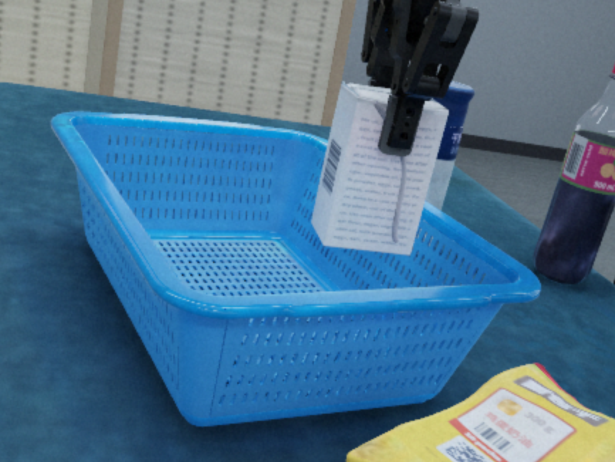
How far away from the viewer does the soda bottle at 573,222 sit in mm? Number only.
827
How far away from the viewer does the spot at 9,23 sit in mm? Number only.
1330
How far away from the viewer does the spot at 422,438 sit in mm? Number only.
346
